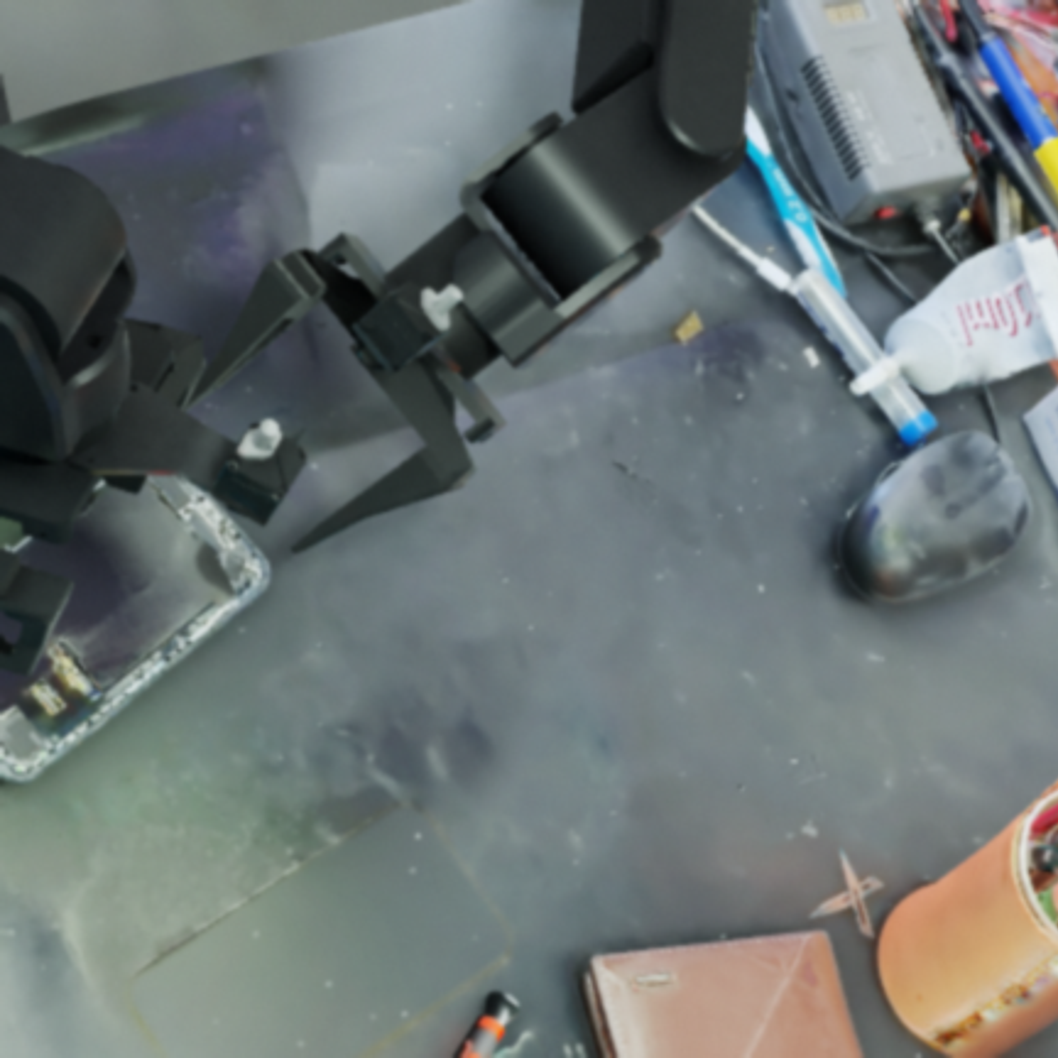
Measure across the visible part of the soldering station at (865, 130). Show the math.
True span: about 6.8 cm
Edge pixels: (808, 156), (937, 98)
Span in the image = sqrt((937 - 808)^2 + (156 - 98)^2) = 141 px
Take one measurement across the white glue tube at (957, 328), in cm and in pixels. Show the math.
True span: about 5.2 cm
Edge pixels: (939, 284), (981, 384)
Span in the image = sqrt((981 - 939)^2 + (384 - 284)^2) = 108 px
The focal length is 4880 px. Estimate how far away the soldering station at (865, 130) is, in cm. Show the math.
Depth = focal length * true span / span in the image = 4880 * 6.8 / 141 = 235.3 cm
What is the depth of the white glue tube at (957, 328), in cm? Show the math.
Depth = focal length * true span / span in the image = 4880 * 5.2 / 108 = 235.0 cm
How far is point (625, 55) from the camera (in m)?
2.079
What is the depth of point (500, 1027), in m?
2.030
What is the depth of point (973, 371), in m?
2.293
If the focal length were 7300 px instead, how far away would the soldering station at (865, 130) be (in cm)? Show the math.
Depth = focal length * true span / span in the image = 7300 * 6.8 / 141 = 352.1 cm
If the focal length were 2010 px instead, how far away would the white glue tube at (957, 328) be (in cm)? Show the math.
Depth = focal length * true span / span in the image = 2010 * 5.2 / 108 = 96.8 cm
